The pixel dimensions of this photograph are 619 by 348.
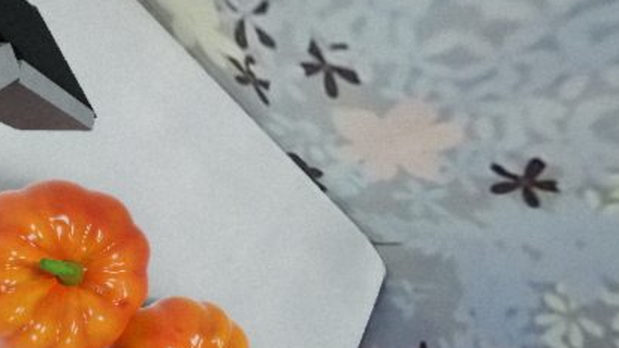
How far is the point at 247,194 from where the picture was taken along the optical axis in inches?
12.88

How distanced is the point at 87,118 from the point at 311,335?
10.37 inches

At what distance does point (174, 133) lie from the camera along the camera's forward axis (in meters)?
0.294

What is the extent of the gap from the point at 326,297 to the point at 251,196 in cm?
10.8

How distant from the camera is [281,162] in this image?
355 millimetres

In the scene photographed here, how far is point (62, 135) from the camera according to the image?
24.6 cm

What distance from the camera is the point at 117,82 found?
273 millimetres

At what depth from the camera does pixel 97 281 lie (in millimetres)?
192

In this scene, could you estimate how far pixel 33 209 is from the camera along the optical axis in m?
0.179

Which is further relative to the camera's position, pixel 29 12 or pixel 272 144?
pixel 272 144

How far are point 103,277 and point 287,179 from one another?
0.184m

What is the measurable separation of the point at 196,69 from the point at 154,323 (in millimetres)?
177

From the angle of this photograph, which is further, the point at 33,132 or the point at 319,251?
the point at 319,251

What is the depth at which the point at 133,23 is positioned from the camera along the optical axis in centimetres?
28.7

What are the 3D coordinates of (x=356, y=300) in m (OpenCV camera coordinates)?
(0.040, 0.111, 0.390)

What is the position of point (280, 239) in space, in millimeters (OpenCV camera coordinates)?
(-23, 51, 342)

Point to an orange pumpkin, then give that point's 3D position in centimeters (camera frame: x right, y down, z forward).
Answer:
[42,247], at (-11.1, 3.0, 17.8)

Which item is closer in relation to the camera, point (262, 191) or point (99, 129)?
point (99, 129)
